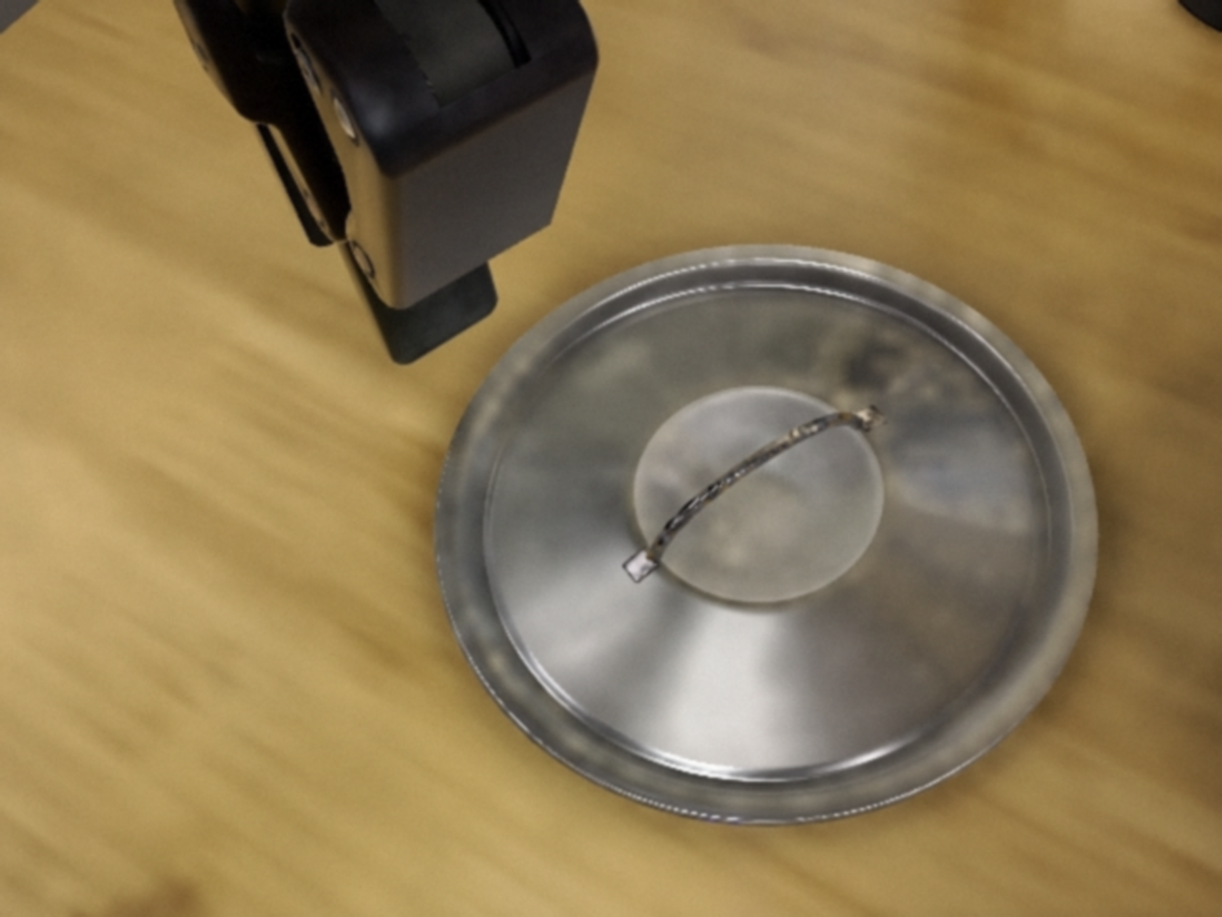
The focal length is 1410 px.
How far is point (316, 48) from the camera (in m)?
0.145
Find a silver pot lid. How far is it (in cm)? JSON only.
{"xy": [846, 554], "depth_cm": 25.0}
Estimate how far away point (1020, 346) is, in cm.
28.0
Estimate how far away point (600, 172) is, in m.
0.316
